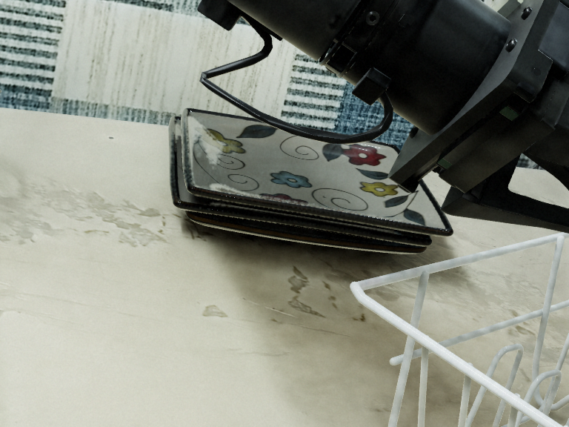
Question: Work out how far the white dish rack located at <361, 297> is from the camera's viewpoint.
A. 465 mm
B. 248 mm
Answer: A.

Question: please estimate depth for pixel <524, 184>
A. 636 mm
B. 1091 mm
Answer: B.

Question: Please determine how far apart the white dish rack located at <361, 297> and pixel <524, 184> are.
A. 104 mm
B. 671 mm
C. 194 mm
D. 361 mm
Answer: B.

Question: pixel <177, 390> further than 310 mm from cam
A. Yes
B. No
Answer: A.

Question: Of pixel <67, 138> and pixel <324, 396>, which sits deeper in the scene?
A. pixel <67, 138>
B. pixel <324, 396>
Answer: A.

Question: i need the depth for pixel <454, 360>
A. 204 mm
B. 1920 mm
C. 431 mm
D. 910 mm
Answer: C.

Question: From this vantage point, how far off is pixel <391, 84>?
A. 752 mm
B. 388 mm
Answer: B.

